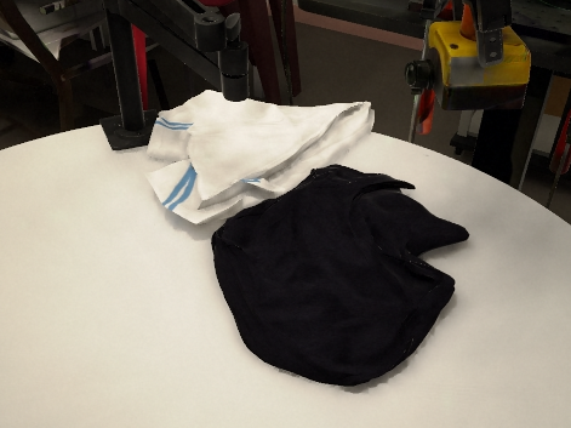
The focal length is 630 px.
For the point at [524, 210] versus the emergency stop button at [454, 39], the deeper object is the point at [524, 210].
The black cloth at [293, 279] sits 61 centimeters from the camera.
Measured from the camera, the black stand at [173, 26] is 63 centimeters away.
The distance between the lens and the point at [222, 46] is 54 centimeters.
The point at [18, 315] appears at a camera distance of 60 centimeters.
Measured from the camera, the point at [198, 229] is 70 centimeters away.
The camera sees the point at [206, 267] at a depth of 65 centimeters.
